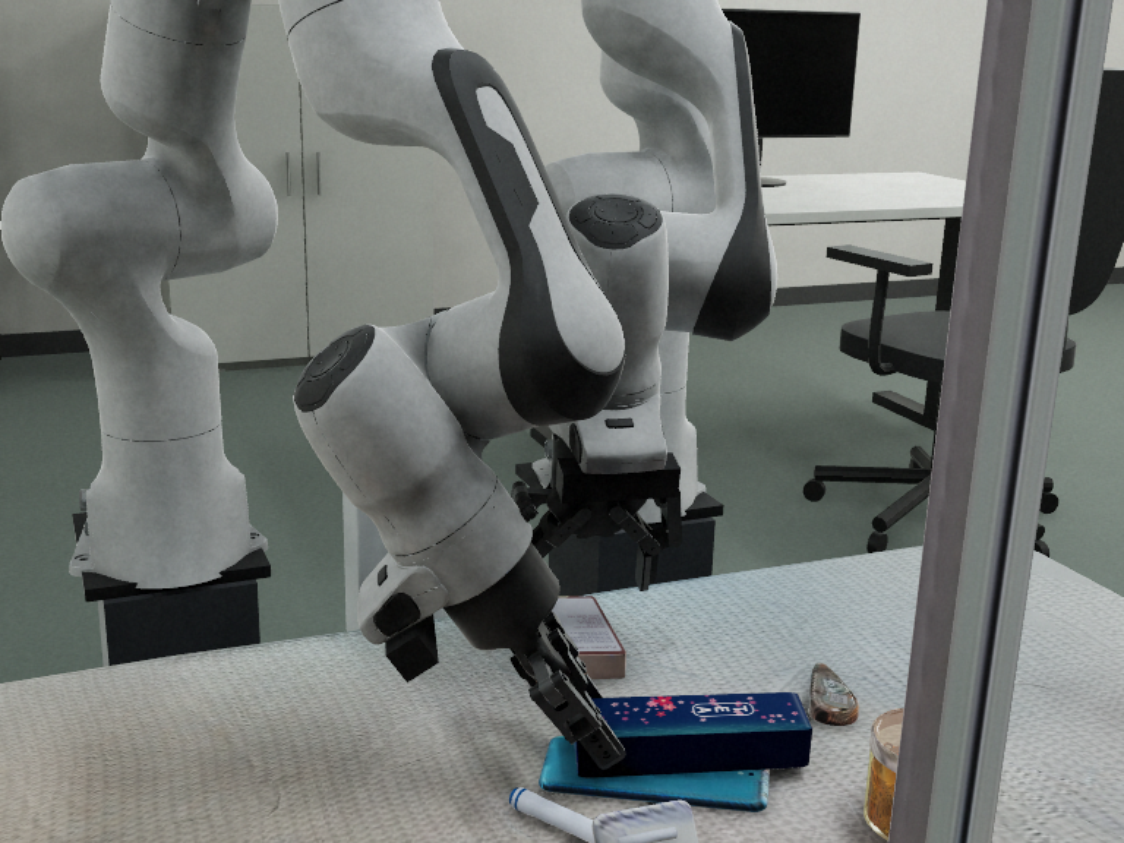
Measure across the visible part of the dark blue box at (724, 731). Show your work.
Real size ≈ 14.2 cm
Edge pixels: (616, 737), (811, 727)
Apparent size = √((811 - 616)² + (737 - 727)²) = 195 px
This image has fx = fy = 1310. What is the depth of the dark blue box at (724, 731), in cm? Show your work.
Depth = focal length · real size / apparent size = 1310 · 14.2 / 195 = 95.4 cm
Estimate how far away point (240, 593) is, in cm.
125.6
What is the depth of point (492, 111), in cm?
86.1
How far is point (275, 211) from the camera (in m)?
1.240
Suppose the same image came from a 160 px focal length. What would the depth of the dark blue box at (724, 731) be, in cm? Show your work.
Depth = focal length · real size / apparent size = 160 · 14.2 / 195 = 11.7 cm
